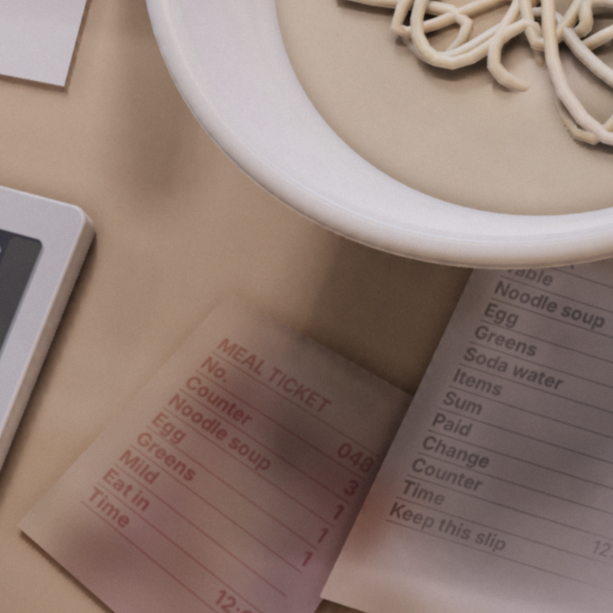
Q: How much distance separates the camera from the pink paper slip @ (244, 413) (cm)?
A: Around 76.8 cm
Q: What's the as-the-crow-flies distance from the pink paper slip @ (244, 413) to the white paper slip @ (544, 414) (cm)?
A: Around 8.4 cm
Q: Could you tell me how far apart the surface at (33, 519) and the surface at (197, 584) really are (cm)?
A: Around 5.3 cm
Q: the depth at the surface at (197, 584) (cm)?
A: Around 75.4 cm
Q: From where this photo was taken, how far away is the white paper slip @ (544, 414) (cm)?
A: Around 74.5 cm
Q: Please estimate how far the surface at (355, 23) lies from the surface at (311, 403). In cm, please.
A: Around 10.7 cm
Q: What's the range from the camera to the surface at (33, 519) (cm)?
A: Around 77.3 cm
